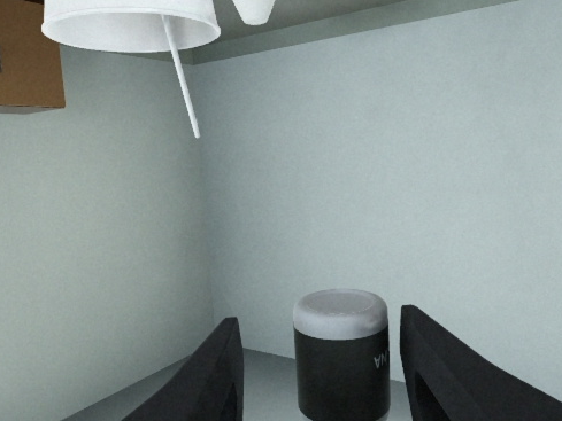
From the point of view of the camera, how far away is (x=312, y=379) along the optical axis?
0.110m

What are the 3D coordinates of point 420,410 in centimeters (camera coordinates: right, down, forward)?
(2.8, 4.1, 10.1)

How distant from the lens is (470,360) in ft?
0.267

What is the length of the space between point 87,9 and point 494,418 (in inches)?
6.90

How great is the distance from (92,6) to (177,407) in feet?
0.497

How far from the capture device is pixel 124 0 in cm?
17.7

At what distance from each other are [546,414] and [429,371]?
2.8 cm

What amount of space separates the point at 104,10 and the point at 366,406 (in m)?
0.153

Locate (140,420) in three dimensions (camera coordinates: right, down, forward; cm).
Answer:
(-2.0, 3.0, 7.2)

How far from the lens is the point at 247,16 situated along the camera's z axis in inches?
7.47

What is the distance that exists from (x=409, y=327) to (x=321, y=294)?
0.082ft

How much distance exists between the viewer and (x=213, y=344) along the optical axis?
0.098 meters

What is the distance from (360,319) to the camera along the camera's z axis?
10.6cm

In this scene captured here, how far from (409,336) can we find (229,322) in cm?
3.9

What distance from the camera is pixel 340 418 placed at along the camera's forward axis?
10.9 centimetres

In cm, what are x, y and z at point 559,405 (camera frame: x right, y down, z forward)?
(3.7, 2.6, 6.6)

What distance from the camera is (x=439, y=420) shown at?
0.325ft

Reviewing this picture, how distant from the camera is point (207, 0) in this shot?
200 mm
